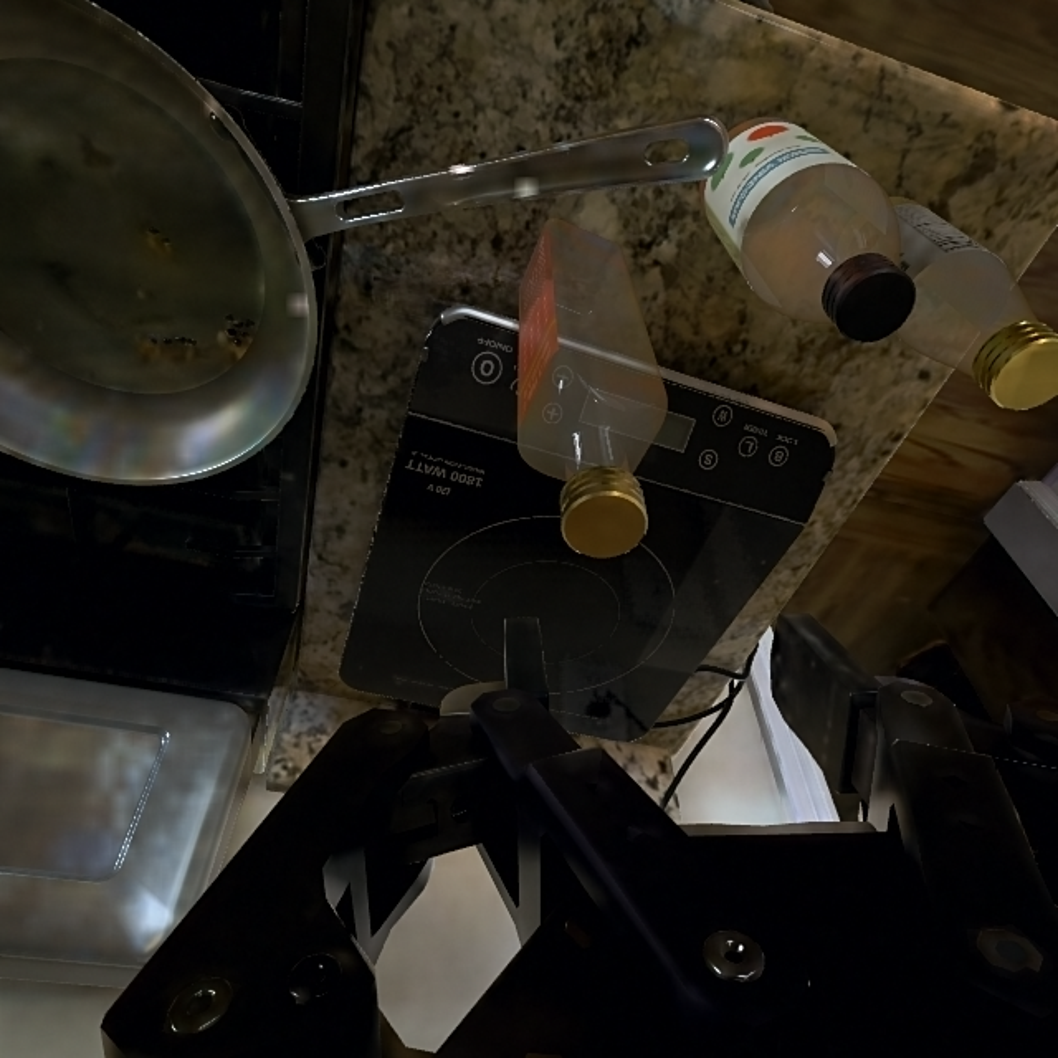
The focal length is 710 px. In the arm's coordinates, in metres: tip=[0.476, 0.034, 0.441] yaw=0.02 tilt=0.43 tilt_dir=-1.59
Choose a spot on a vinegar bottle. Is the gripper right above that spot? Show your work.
Vinegar bottle: pixel (581, 422)
Going straight down, the gripper lands at: (574, 212)
Offset right in the image ~ -0.007 m
Offset up in the image ~ -0.019 m
Image right, in the arm's axes = (cos(yaw), sin(yaw)) = (cos(0.02), sin(0.02)) = (1.000, 0.020)
Image up, in the arm's axes = (-sin(yaw), cos(yaw)) = (-0.020, 1.000)
Move = offset right * image right + offset up * image up = -0.007 * (1.000, 0.020) + (-0.019) * (-0.020, 1.000) = (-0.007, -0.019) m
New position = tip + move = (0.476, 0.034) + (-0.007, -0.019) = (0.469, 0.015) m
Distance to move = sqrt((-0.007)**2 + (-0.019)**2) = 0.02025 m
Lined up (within 0.02 m)? 0.02025 >= 0.02, so no
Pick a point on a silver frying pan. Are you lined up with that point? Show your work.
Silver frying pan: pixel (106, 240)
Going straight down, the gripper lands at: (574, 212)
Offset right in the image ~ -0.269 m
Offset up in the image ~ -0.007 m
Image right, in the arm's axes = (cos(yaw), sin(yaw)) = (cos(0.02), sin(0.02)) = (1.000, 0.020)
Image up, in the arm's axes = (-sin(yaw), cos(yaw)) = (-0.020, 1.000)
Move = offset right * image right + offset up * image up = -0.269 * (1.000, 0.020) + (-0.007) * (-0.020, 1.000) = (-0.269, -0.012) m
New position = tip + move = (0.476, 0.034) + (-0.269, -0.012) = (0.207, 0.022) m
Distance to move = sqrt((-0.269)**2 + (-0.012)**2) = 0.269 m
Lined up (within 0.02 m)? 0.269 >= 0.02, so no
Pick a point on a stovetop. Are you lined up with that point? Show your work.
Stovetop: pixel (301, 448)
Going straight down, the gripper lands at: (574, 212)
Offset right in the image ~ -0.190 m
Offset up in the image ~ -0.156 m
Image right, in the arm's axes = (cos(yaw), sin(yaw)) = (cos(0.02), sin(0.02)) = (1.000, 0.020)
Image up, in the arm's axes = (-sin(yaw), cos(yaw)) = (-0.020, 1.000)
Move = offset right * image right + offset up * image up = -0.190 * (1.000, 0.020) + (-0.156) * (-0.020, 1.000) = (-0.187, -0.160) m
New position = tip + move = (0.476, 0.034) + (-0.187, -0.160) = (0.289, -0.126) m
Distance to move = sqrt((-0.187)**2 + (-0.160)**2) = 0.246 m
Lined up (within 0.02 m)? 0.246 >= 0.02, so no
